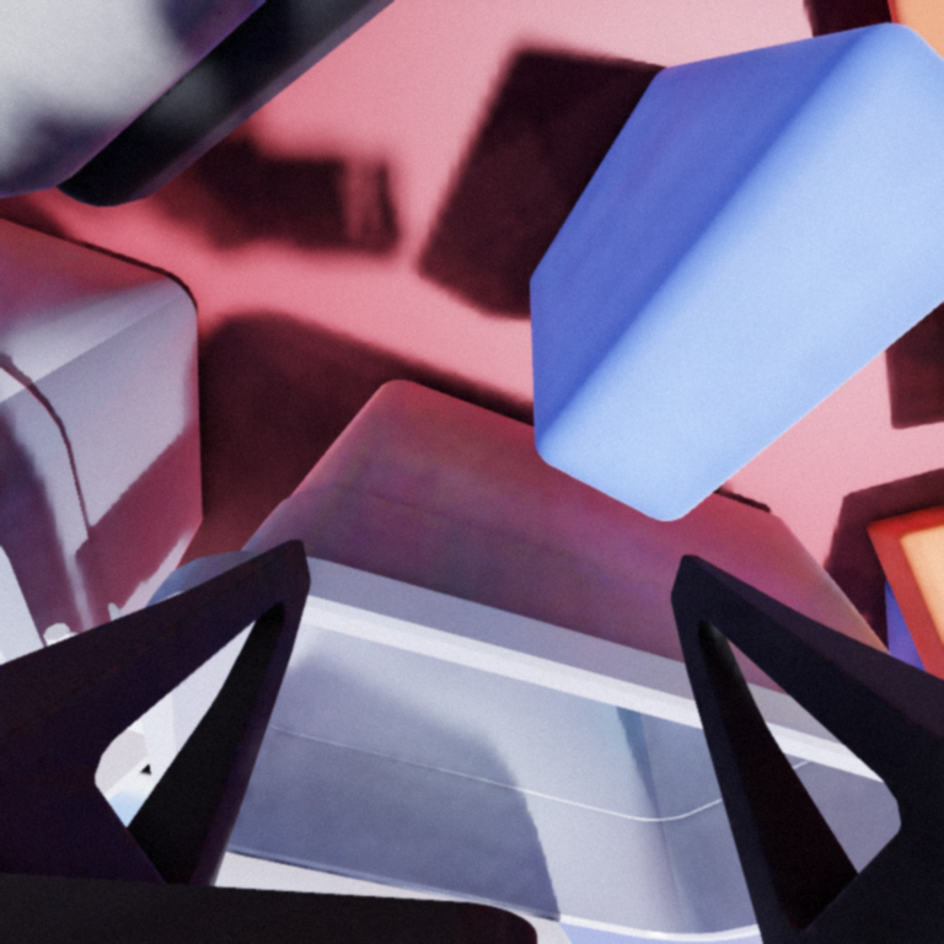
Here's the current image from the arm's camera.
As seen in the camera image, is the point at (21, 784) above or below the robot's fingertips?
Below.
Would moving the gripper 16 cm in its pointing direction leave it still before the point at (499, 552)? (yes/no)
No.
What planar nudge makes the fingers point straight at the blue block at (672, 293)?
5 cm right, 5 cm up.
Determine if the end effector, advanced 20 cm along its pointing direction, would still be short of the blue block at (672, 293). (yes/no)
No.
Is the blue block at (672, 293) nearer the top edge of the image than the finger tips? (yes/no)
Yes.
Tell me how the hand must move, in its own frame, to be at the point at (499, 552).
1 cm right, 9 cm down, 11 cm forward.
